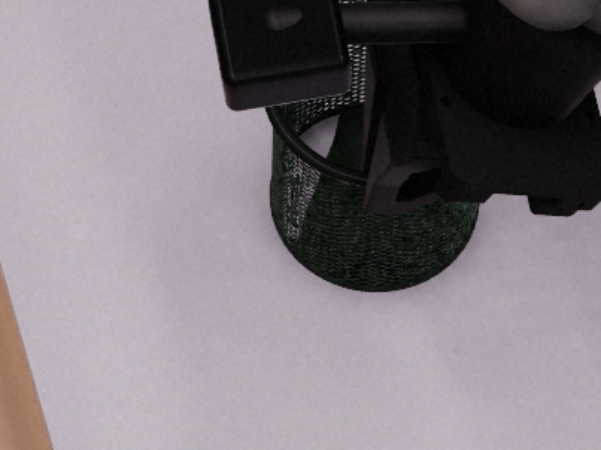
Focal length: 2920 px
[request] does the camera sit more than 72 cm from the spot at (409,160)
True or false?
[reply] true
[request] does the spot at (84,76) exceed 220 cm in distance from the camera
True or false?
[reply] false
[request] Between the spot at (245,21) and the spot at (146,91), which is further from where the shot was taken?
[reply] Farther: the spot at (146,91)
